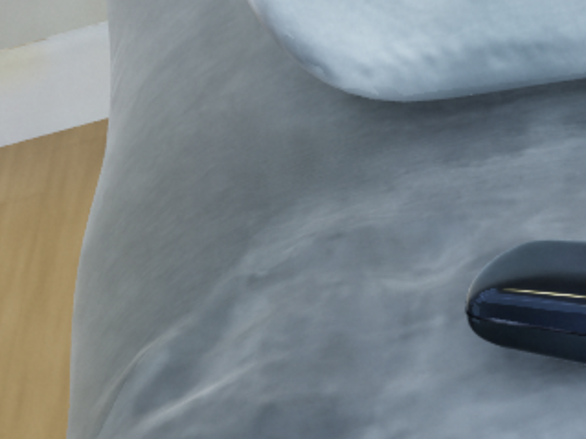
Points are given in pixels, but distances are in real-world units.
The vector from the spot at (533, 259) to the spot at (539, 6) has a length of 179 mm.
From the lens, the spot at (493, 269) is about 1184 mm away.
Measured from the camera, the spot at (583, 261) is 1176 mm away.
Relative to the camera, the spot at (570, 24) sits at a depth of 1336 mm.
